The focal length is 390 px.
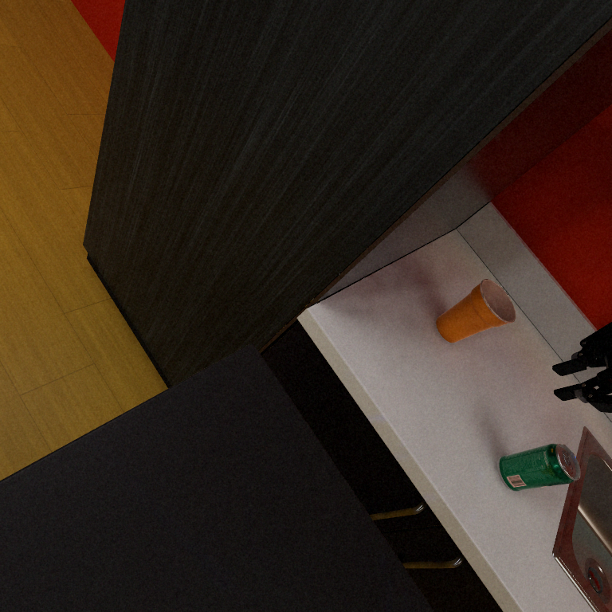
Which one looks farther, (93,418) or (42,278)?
(42,278)

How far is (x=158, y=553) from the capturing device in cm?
34.2

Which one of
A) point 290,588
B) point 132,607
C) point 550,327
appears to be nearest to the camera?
point 132,607

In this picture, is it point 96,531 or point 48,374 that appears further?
point 48,374

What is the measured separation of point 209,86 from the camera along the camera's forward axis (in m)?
0.590

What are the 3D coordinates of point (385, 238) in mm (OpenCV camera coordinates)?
(100, -85, 488)

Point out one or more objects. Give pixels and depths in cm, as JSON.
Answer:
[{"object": "green can", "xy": [551, 461], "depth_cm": 55.9}, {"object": "orange cup", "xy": [476, 316], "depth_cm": 66.5}]

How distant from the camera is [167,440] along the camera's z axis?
15.41 inches

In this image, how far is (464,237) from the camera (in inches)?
39.35

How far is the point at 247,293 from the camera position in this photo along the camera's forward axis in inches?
27.78

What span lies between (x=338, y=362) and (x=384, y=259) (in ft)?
0.667

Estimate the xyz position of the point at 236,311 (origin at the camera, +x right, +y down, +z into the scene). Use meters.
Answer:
(-0.135, 0.010, 0.747)

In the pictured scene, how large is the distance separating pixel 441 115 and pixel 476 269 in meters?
0.630

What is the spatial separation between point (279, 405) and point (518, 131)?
41.4 centimetres

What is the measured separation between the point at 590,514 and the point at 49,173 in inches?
71.42

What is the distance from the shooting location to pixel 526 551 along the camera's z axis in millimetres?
572

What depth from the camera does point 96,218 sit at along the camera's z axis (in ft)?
3.321

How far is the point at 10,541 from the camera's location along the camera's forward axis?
0.975 feet
